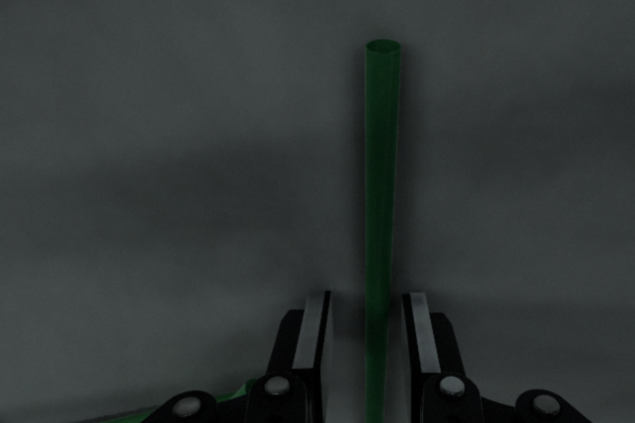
Q1. Quick one: is the spot at (399, 390) leftward of the tool tip? True or false?
A1. False

Q2. How much more must the gripper move forward for its fingers to be level with the spot at (358, 353)?
A2. About 1.1cm.

Q3. Say the depth of the spot at (399, 390).
A3. The depth is 18.7cm.

